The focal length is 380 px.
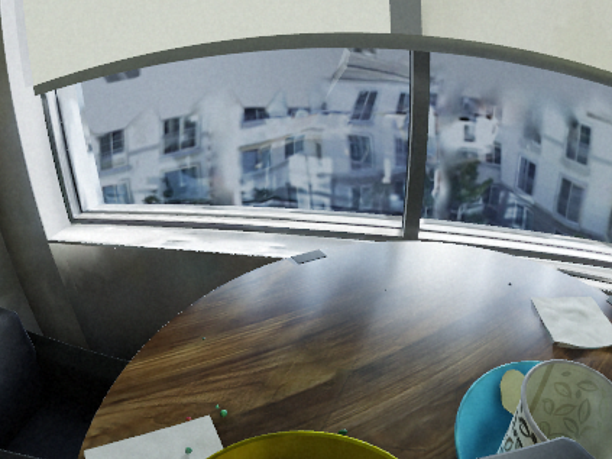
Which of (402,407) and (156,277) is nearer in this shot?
(402,407)

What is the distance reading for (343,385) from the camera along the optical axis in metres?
0.34

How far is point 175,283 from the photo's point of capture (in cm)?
112.8

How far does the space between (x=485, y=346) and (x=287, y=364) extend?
23.2 centimetres

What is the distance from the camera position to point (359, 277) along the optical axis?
0.53m

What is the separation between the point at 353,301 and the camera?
18.72 inches

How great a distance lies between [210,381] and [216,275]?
0.76 meters

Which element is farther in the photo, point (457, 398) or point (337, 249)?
point (337, 249)

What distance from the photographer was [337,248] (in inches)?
24.14

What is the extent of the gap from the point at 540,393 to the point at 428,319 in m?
0.23

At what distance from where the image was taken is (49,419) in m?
0.96

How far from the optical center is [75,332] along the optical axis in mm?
1378

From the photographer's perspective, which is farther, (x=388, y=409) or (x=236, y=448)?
(x=388, y=409)

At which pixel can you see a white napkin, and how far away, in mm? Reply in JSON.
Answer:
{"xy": [566, 316], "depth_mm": 432}

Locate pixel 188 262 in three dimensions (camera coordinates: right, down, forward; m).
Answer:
(-0.350, 0.097, 1.083)

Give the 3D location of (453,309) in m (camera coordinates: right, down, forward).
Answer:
(0.195, 0.099, 0.459)

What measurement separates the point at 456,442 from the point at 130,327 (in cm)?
132.8

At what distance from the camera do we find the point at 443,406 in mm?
316
